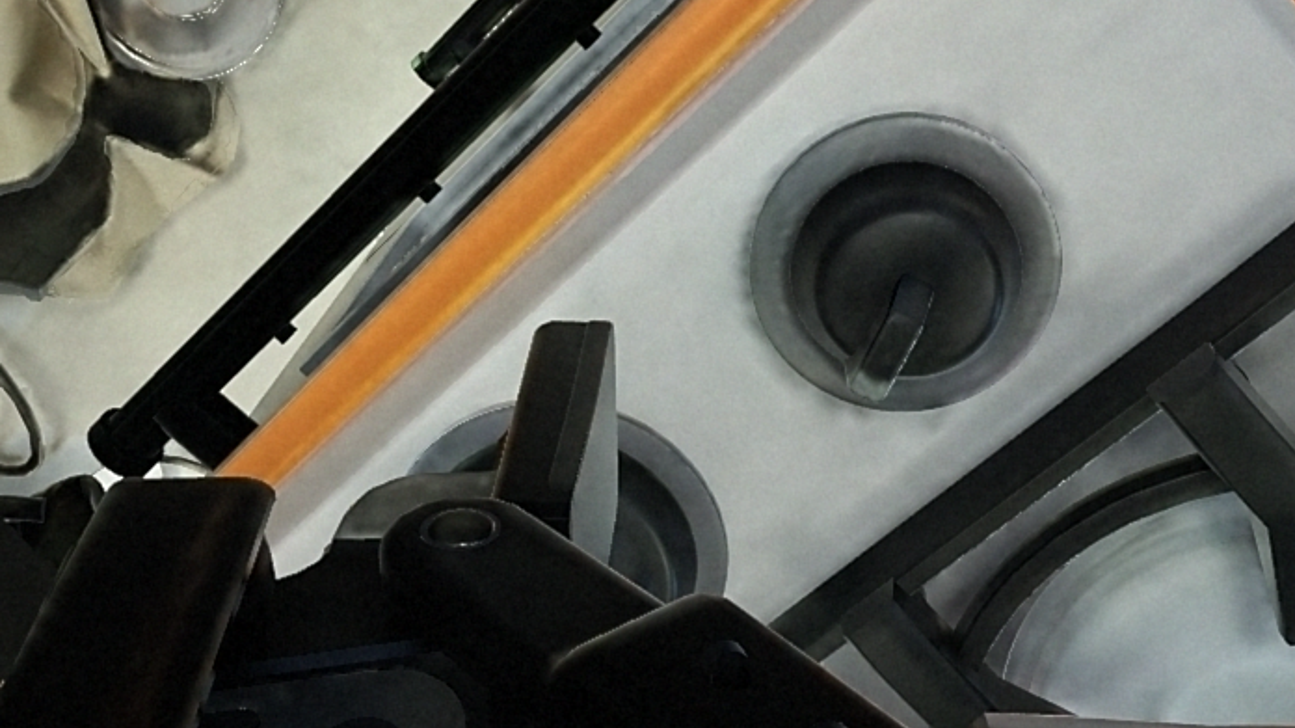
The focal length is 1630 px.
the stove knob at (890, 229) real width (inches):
1.4
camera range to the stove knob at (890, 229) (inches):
9.6
